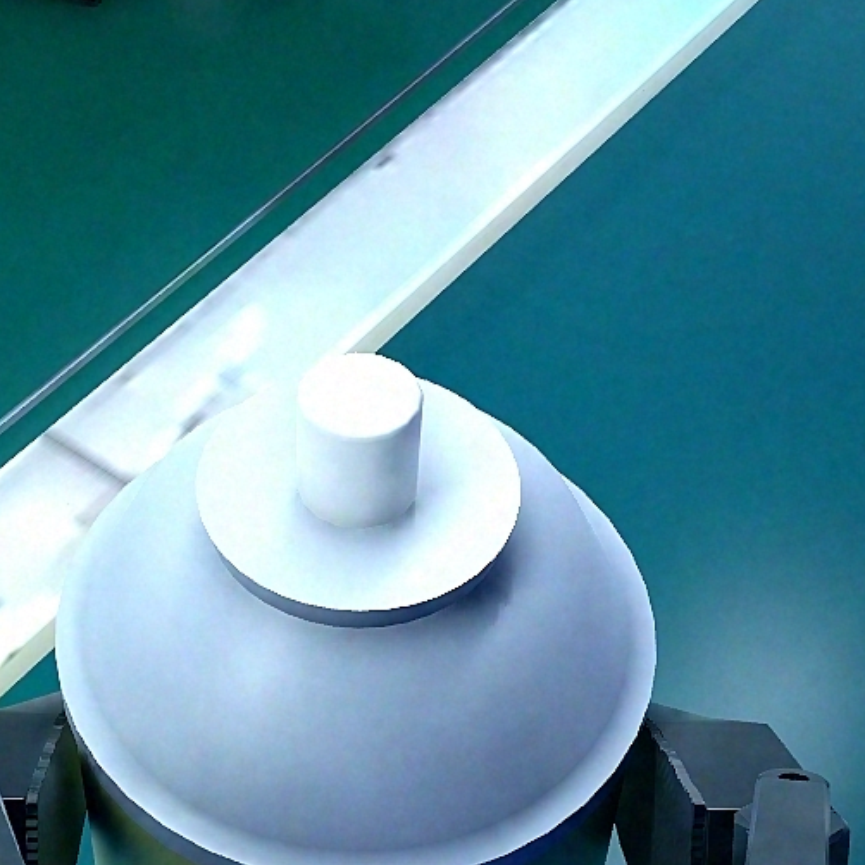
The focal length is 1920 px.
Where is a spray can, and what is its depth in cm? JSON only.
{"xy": [333, 664], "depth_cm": 18.2}
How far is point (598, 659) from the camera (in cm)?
19.3
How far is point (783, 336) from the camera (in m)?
0.52
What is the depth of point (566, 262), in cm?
54.1
